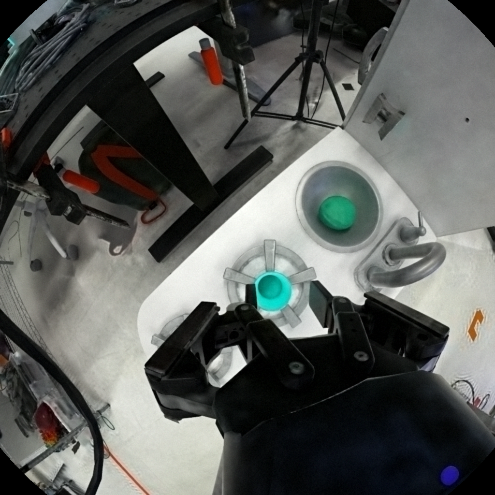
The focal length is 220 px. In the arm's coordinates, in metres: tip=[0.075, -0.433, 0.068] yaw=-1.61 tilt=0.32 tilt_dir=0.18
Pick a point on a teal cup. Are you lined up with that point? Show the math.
Teal cup: at (275, 298)
Going straight down, the gripper lands at: (272, 280)
Offset right in the picture ≈ 0.003 m
Offset up in the picture ≈ -0.027 m
Picture right, in the arm's axes = (cos(yaw), sin(yaw)) = (cos(-1.61), sin(-1.61)) = (-0.039, -0.999)
Picture up, in the arm's axes = (-sin(yaw), cos(yaw)) = (0.999, -0.039)
Move = offset right × picture right + offset up × picture up = 0.003 × (-0.039, -0.999) + (-0.027) × (0.999, -0.039) = (-0.027, -0.002) m
New position = tip + move = (0.075, -0.433) + (-0.027, -0.002) = (0.048, -0.435) m
Distance to move = √((-0.027)² + (-0.002)²) = 0.027 m
Lined up (within 0.02 m)? 0.027 ≥ 0.02, so no
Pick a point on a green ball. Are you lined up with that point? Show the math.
Green ball: at (336, 212)
Going straight down, the gripper lands at: (272, 280)
Offset right in the picture ≈ 0.116 m
Offset up in the picture ≈ 0.109 m
Picture right, in the arm's axes = (cos(yaw), sin(yaw)) = (cos(-1.61), sin(-1.61)) = (-0.039, -0.999)
Picture up, in the arm's axes = (-sin(yaw), cos(yaw)) = (0.999, -0.039)
Move = offset right × picture right + offset up × picture up = 0.116 × (-0.039, -0.999) + 0.109 × (0.999, -0.039) = (0.104, -0.120) m
New position = tip + move = (0.075, -0.433) + (0.104, -0.120) = (0.179, -0.553) m
Distance to move = √(0.104² + (-0.120)²) = 0.159 m
Lined up (within 0.02 m)? 0.159 ≥ 0.02, so no
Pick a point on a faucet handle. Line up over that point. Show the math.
Faucet handle: at (411, 235)
Going straight down, the gripper lands at: (272, 280)
Offset right in the picture ≈ 0.236 m
Offset up in the picture ≈ 0.060 m
Picture right, in the arm's axes = (cos(yaw), sin(yaw)) = (cos(-1.61), sin(-1.61)) = (-0.039, -0.999)
Picture up, in the arm's axes = (-sin(yaw), cos(yaw)) = (0.999, -0.039)
Move = offset right × picture right + offset up × picture up = 0.236 × (-0.039, -0.999) + 0.060 × (0.999, -0.039) = (0.051, -0.238) m
New position = tip + move = (0.075, -0.433) + (0.051, -0.238) = (0.126, -0.671) m
Distance to move = √(0.051² + (-0.238)²) = 0.243 m
Already lined up (within 0.02 m)? 0.243 ≥ 0.02, so no
